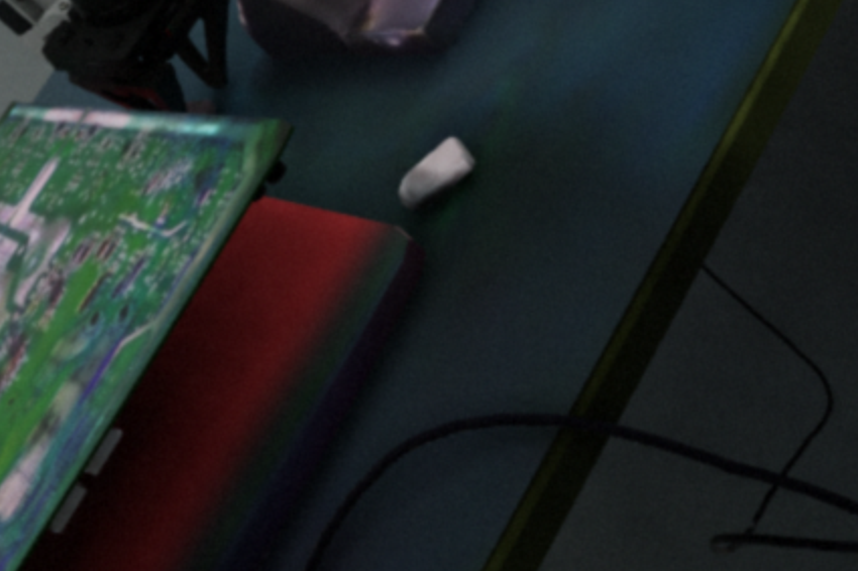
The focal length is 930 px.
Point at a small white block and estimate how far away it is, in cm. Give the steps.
Pixel: (451, 162)
Edges: (402, 202), (466, 149)
Apparent size = sqrt((466 - 402)**2 + (202 - 149)**2) = 83 px
Actual size ~ 3.5 cm
Distance = focal length * actual size / apparent size = 930 * 3.5 / 83 = 39.2 cm
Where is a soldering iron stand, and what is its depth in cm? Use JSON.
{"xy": [315, 3], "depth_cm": 49.5}
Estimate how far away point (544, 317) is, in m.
0.33
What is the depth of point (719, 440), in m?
1.07
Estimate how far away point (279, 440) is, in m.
0.37
